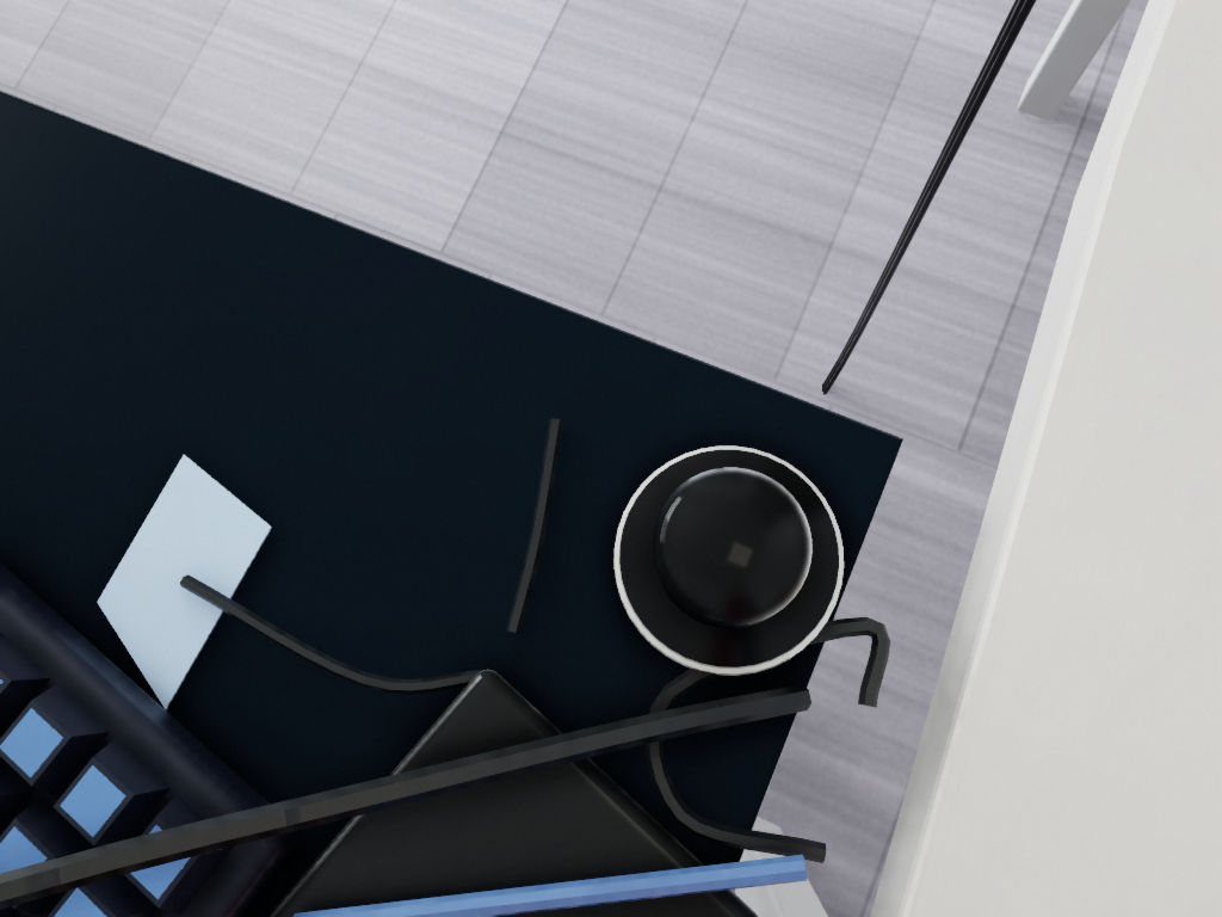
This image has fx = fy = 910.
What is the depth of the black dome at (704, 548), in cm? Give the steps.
True size ~ 5.0 cm
Endpoints: (625, 509), (831, 612)
Size in the image = sqrt((831 - 625)**2 + (612 - 509)**2) = 230 px
Depth = focal length * true size / size in the image = 910 * 5.0 / 230 = 19.8 cm
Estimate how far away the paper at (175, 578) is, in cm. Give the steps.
True size ~ 4.4 cm
Endpoints: (131, 656), (227, 489)
Size in the image = sqrt((227 - 131)**2 + (656 - 489)**2) = 193 px
Depth = focal length * true size / size in the image = 910 * 4.4 / 193 = 20.7 cm
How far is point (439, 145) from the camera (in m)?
1.06
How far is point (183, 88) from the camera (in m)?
1.11
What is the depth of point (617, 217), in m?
1.02
